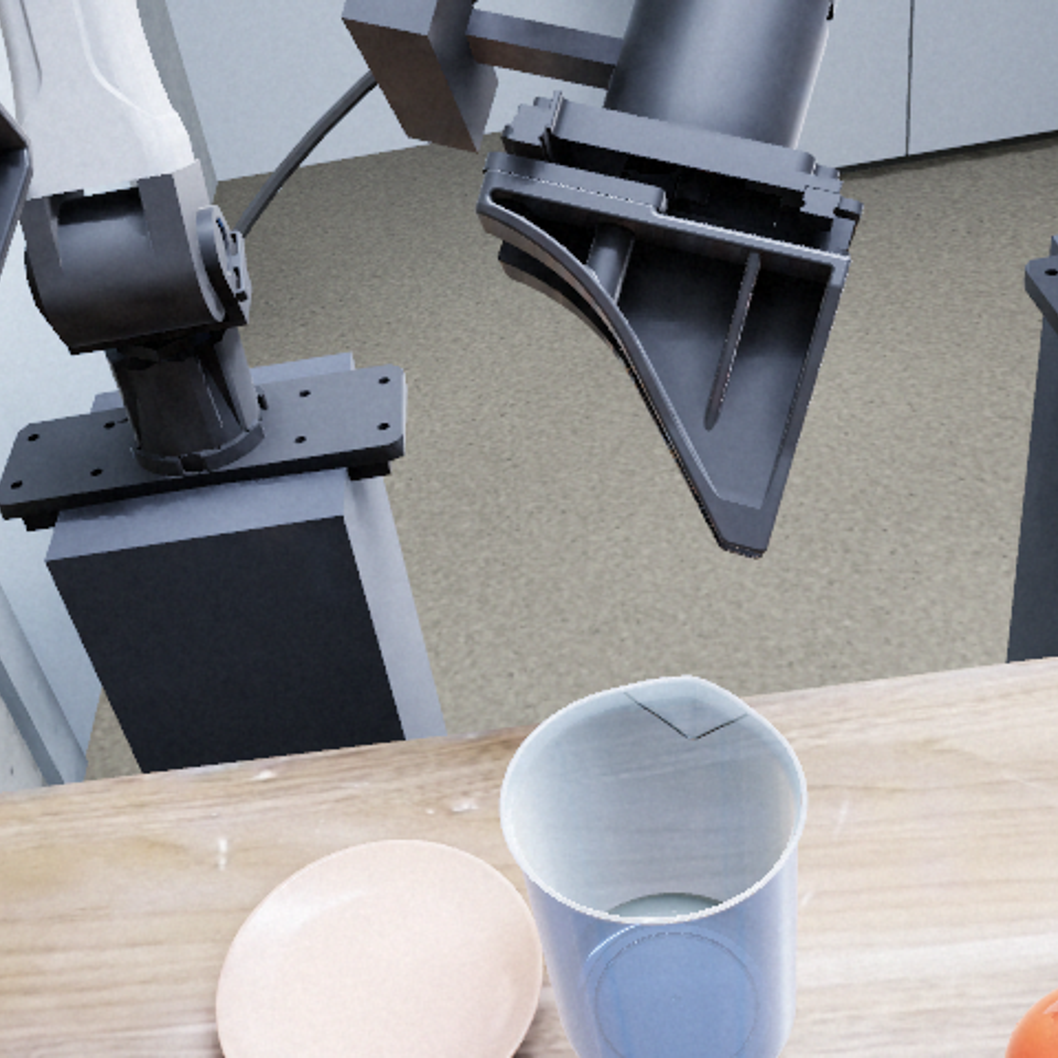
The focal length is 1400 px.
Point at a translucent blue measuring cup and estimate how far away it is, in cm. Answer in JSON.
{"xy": [646, 966], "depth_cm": 33.7}
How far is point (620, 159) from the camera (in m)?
0.40
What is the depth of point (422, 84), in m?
0.41
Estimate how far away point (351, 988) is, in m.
0.43
